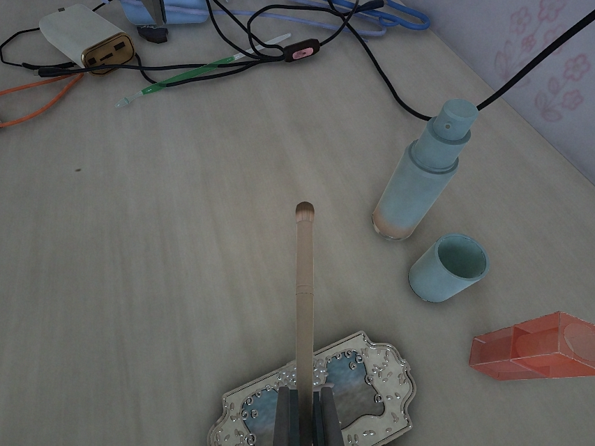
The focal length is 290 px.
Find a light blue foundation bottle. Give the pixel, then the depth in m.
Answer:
(396,221), 0.219 m

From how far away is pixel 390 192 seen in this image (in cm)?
20.6

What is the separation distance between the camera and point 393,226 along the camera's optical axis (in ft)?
0.739

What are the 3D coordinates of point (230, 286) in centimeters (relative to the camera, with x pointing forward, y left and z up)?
(21.9, 5.0, -4.8)

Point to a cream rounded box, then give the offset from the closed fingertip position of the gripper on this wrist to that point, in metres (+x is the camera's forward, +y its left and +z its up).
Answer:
(74, 36), offset (0.209, 0.250, 0.277)

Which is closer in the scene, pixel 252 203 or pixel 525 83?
pixel 252 203

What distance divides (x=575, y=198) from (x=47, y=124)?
0.512 metres

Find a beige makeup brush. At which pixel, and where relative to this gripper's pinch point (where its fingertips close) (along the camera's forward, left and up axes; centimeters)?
(304, 240), offset (3.6, -0.1, 6.1)

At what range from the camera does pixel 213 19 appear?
35.2cm

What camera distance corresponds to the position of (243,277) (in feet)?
0.731

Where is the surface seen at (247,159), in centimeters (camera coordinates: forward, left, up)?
(28.2, 4.8, 6.1)

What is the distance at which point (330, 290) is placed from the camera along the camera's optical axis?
0.720 feet

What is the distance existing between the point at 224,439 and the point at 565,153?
37.3 centimetres

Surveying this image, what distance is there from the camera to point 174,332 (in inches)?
7.94

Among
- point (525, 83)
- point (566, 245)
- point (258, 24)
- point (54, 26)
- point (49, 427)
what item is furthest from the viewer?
point (258, 24)

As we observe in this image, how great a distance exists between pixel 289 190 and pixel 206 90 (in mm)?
168

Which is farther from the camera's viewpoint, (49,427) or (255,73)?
(255,73)

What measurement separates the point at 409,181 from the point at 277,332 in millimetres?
132

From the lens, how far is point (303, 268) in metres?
0.139

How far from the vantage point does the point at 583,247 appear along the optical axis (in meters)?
0.244

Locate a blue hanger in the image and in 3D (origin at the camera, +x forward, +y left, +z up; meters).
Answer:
[416, 12], at (0.403, -0.160, 0.284)

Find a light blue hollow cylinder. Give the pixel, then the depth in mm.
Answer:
(451, 276), 177 mm

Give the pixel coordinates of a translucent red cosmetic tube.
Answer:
(574, 353)
